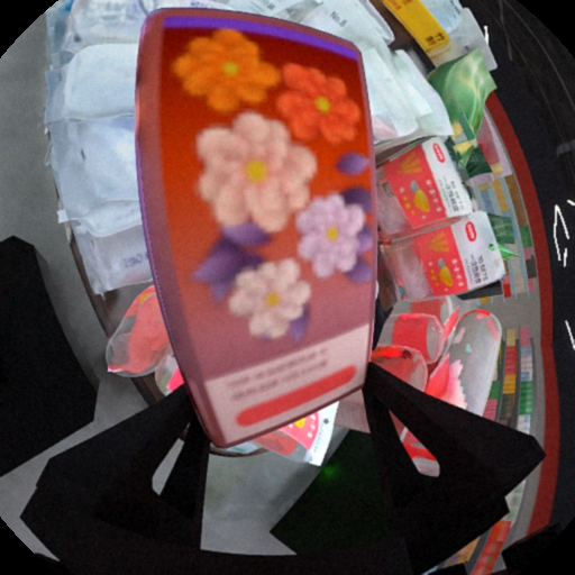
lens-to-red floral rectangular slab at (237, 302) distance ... 0.064 metres
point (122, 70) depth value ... 0.111 metres
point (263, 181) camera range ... 0.058 metres
